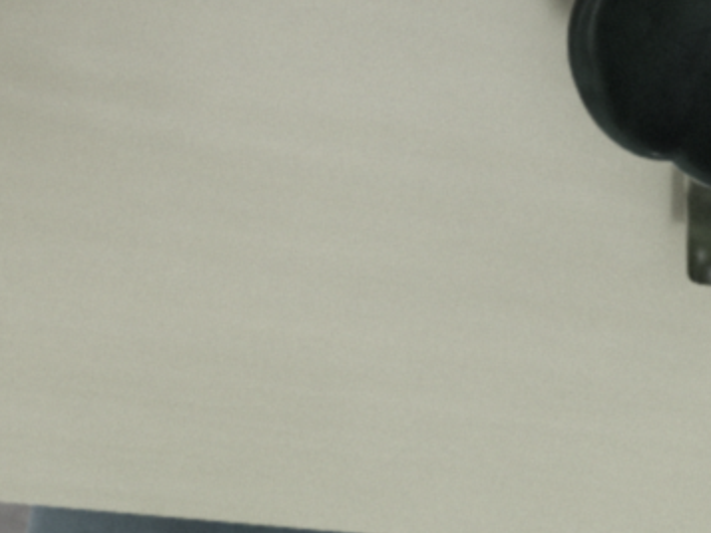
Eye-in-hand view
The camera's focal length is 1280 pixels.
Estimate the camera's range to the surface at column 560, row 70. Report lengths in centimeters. 19.1 centimeters
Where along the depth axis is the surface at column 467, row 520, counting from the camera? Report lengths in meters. 0.332 meters
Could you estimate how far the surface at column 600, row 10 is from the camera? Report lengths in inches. 6.1 inches
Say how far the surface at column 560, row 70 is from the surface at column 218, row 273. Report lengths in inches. 3.2 inches
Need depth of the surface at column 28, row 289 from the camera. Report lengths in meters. 0.248 meters
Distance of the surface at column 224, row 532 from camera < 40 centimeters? no
